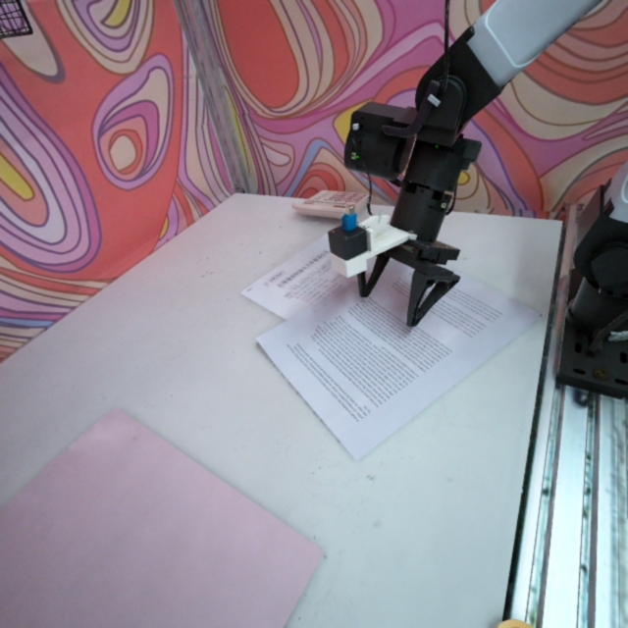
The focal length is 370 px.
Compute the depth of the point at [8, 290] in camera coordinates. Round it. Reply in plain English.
The depth is 59 cm.
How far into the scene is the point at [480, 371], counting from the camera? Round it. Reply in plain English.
Somewhere near 42 cm.
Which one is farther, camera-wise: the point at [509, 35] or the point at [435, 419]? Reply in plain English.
Farther: the point at [435, 419]
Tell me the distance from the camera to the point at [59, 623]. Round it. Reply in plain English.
That's 30 cm.
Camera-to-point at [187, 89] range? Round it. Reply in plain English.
Depth: 80 cm.
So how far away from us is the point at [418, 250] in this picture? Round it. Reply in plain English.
I'd say 39 cm.
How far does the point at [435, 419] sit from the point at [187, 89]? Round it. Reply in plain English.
The distance is about 82 cm.
